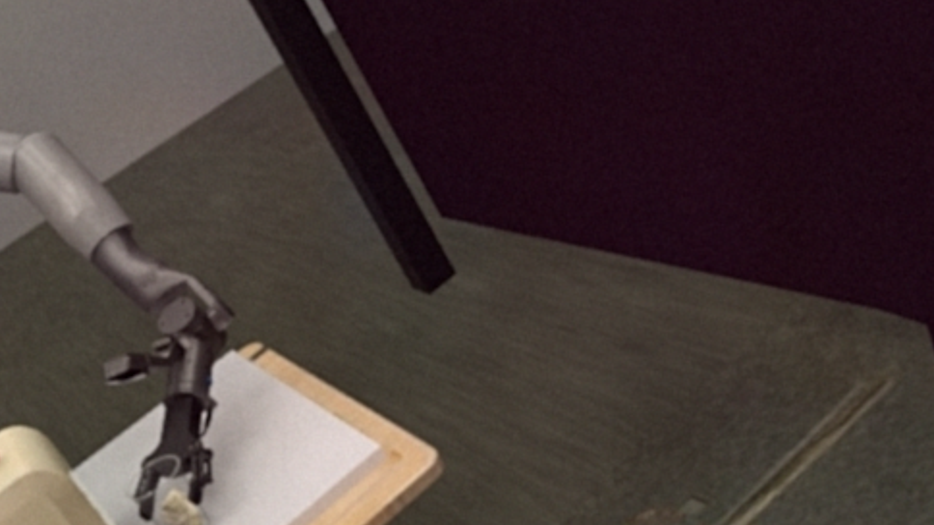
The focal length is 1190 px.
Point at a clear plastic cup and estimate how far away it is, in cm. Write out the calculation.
Pixel: (159, 491)
Edges: (154, 521), (188, 486)
Size in pixels = sqrt((188 - 154)**2 + (521 - 486)**2) = 49 px
Actual size ~ 5.4 cm
Distance = focal length * actual size / size in pixels = 1190 * 5.4 / 49 = 131.1 cm
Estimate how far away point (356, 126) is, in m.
3.09
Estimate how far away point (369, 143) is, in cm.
311.9
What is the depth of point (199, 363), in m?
1.52
